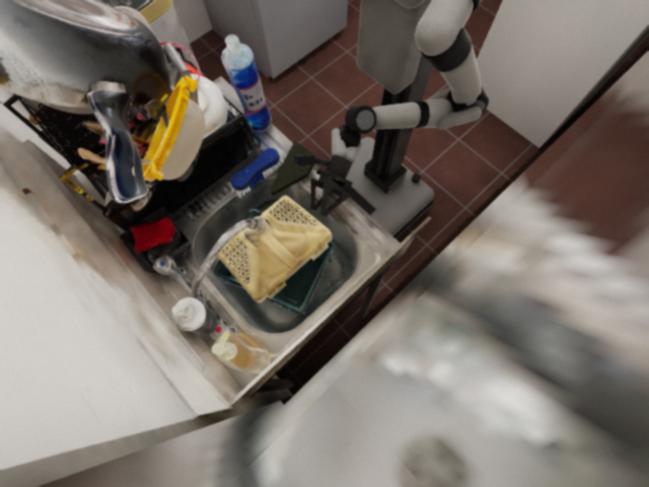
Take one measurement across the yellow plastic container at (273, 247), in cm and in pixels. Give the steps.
Real span ~ 24.6 cm
Edge pixels: (237, 280), (311, 214)
Span in the image = sqrt((311 - 237)**2 + (280 - 214)**2) = 99 px
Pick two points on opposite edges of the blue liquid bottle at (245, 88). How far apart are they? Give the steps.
Real span ~ 6.6 cm
Edge pixels: (236, 91), (261, 84)
Span in the image = sqrt((261 - 236)**2 + (91 - 84)**2) = 26 px
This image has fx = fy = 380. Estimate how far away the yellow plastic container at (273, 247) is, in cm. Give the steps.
Distance from the camera = focal length * real span / span in the image = 380 * 24.6 / 99 = 94.4 cm
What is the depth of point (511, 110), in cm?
205.8
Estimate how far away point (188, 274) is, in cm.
95.7
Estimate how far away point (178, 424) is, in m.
0.467
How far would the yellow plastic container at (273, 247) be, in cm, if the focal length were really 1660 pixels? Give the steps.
Distance from the camera = focal length * real span / span in the image = 1660 * 24.6 / 99 = 412.5 cm
